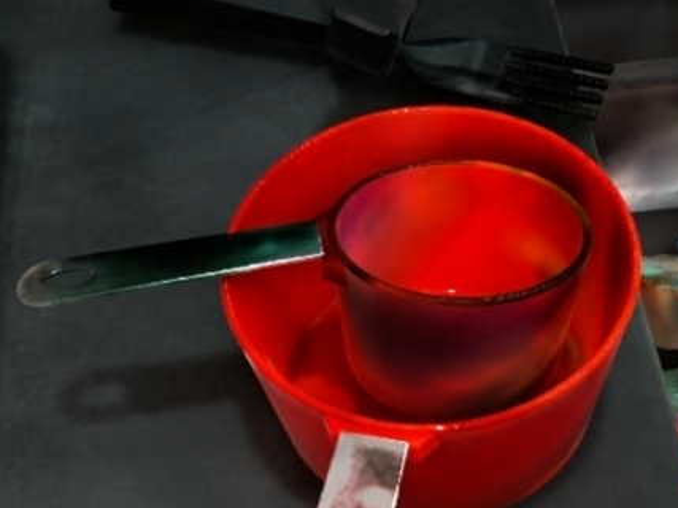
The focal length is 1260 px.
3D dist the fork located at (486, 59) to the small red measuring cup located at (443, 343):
14 centimeters
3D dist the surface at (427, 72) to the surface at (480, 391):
13 centimeters
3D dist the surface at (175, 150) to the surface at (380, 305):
13 centimeters
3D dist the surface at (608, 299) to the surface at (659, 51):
27 centimeters
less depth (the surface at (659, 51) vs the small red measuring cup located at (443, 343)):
the small red measuring cup located at (443, 343)
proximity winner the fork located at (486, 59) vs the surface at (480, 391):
the surface at (480, 391)
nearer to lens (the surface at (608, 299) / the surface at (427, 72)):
the surface at (608, 299)
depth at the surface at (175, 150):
38 centimeters
